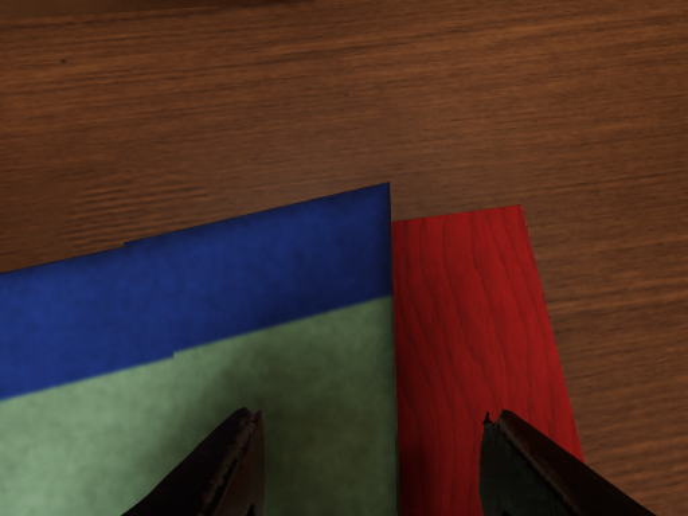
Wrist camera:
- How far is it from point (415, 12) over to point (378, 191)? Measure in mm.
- I'd say 158 mm.
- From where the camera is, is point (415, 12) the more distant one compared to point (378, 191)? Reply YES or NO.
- YES
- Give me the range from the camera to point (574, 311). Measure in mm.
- 239 mm or so.
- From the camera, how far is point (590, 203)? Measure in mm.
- Looks like 252 mm.
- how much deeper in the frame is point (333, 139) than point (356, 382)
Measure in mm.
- About 115 mm.
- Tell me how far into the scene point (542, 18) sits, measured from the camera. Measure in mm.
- I'd estimate 272 mm.
